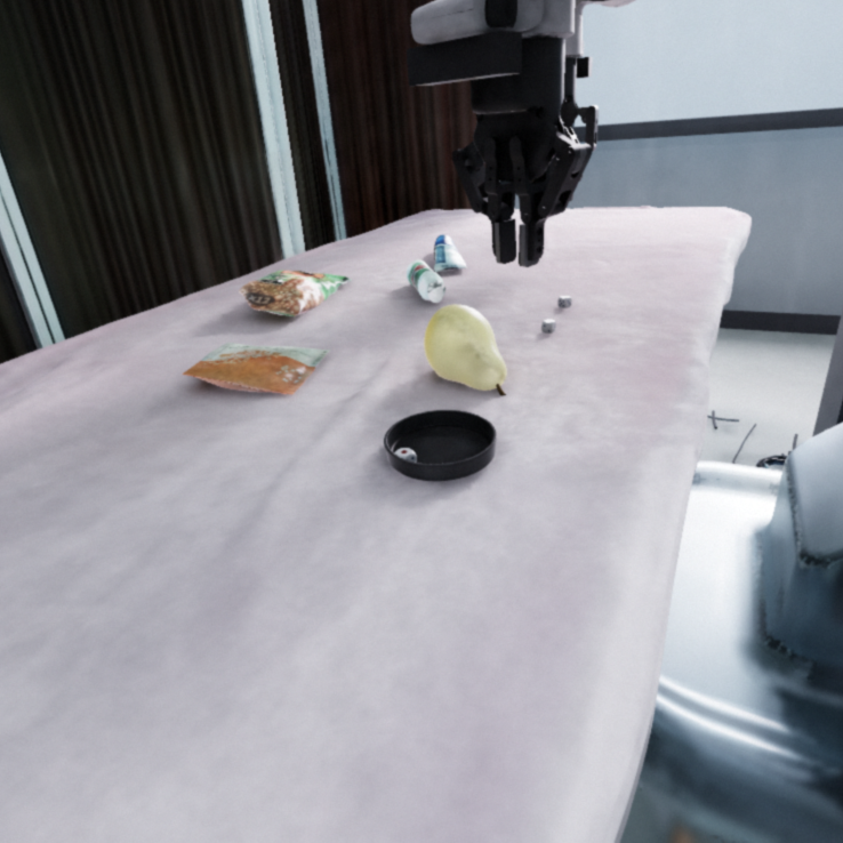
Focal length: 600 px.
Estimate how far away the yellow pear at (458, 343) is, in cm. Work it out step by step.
Physical size ≈ 7.4 cm
Opposite edges: (424, 332), (501, 357)
Apparent size = √((501 - 424)² + (357 - 332)²) = 81 px
Distance from the camera = focal length · physical size / apparent size = 600 · 7.4 / 81 = 54.8 cm
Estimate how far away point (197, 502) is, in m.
0.407
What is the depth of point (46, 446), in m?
0.504
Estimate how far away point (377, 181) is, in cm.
154.9
